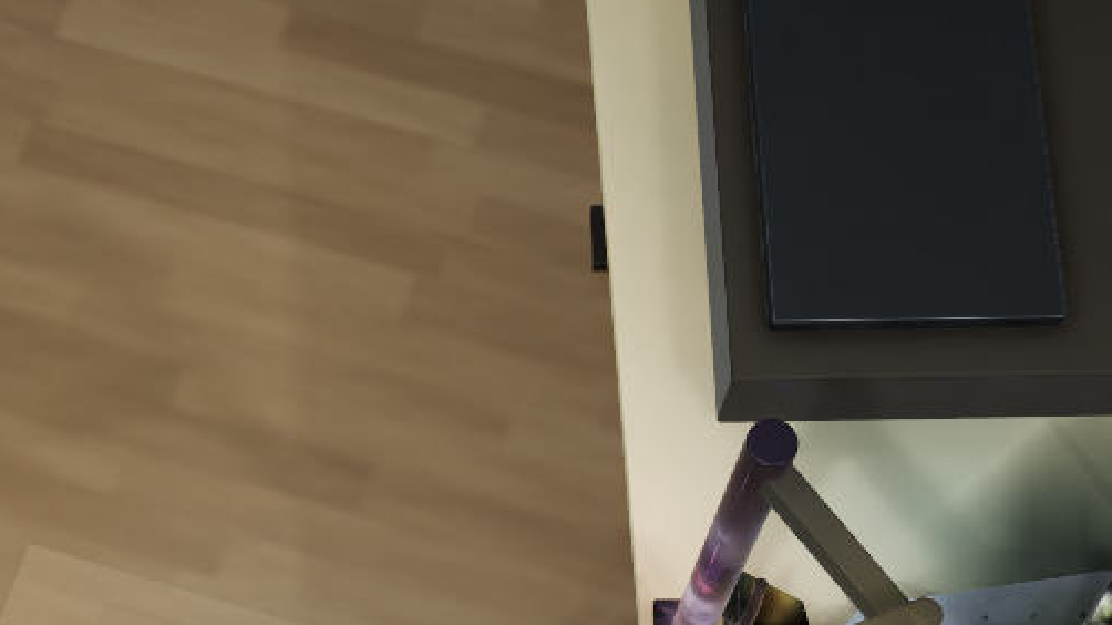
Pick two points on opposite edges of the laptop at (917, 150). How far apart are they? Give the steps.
Real span ≈ 23.7 cm
Edge pixels: (755, 162), (1045, 141)
Apparent span = √((1045 - 755)² + (162 - 141)²) = 291 px
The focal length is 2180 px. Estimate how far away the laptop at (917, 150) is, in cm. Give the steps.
Distance from the camera = focal length · real span / apparent span = 2180 · 23.7 / 291 = 177.5 cm
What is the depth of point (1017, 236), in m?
1.75
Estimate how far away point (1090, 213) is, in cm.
177.9
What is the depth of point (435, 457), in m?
2.62
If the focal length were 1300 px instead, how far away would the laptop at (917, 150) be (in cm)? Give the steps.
Distance from the camera = focal length · real span / apparent span = 1300 · 23.7 / 291 = 105.9 cm
